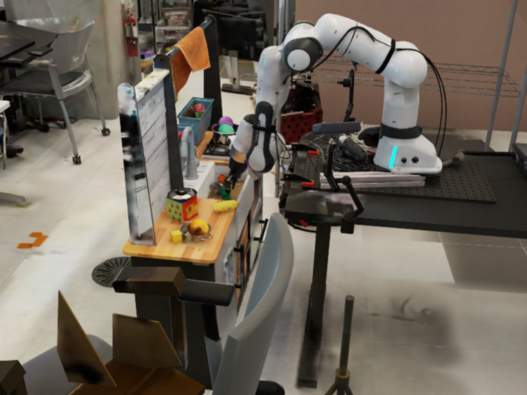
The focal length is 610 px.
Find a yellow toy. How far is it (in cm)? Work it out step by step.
Position in the image: (228, 204)
Edge pixels: (212, 207), (237, 203)
Size in the image = √((237 − 212)² + (207 − 203)²) = 25 px
Physical size ≈ 9.0 cm
Distance = focal length × physical size ÷ size in the image = 610 × 9.0 ÷ 25 = 219.6 cm
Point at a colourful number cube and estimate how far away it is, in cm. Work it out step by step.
Position in the image: (176, 209)
Edge pixels: (166, 209), (197, 208)
Size in the image = √((197 − 166)² + (209 − 208)²) = 31 px
Physical size ≈ 10.3 cm
Distance = focal length × physical size ÷ size in the image = 610 × 10.3 ÷ 31 = 202.7 cm
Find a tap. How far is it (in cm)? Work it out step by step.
Position in the image: (182, 145)
Edge pixels: (186, 127), (187, 156)
Size in the image = √((187 − 186)² + (156 − 127)²) = 29 px
Physical size ≈ 10.7 cm
Distance = focal length × physical size ÷ size in the image = 610 × 10.7 ÷ 29 = 225.1 cm
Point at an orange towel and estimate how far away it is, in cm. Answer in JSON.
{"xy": [193, 56], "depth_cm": 224.4}
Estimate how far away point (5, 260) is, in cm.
283.8
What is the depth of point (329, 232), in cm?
214.4
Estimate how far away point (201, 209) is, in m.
2.110
